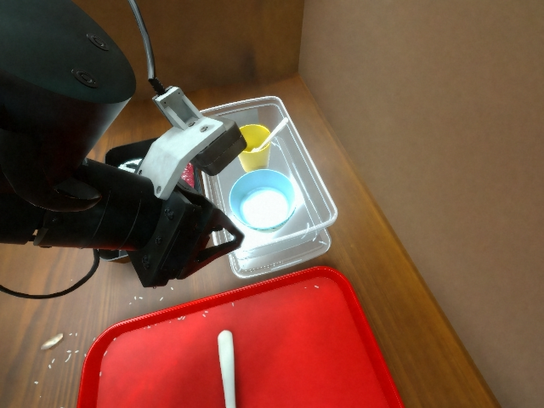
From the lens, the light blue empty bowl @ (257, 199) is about 43.6 cm away.
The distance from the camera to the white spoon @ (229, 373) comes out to 30.6 cm.
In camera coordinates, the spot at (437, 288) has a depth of 35.5 cm.
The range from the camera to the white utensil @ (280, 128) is 38.1 cm.
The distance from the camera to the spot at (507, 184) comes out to 23.2 cm.
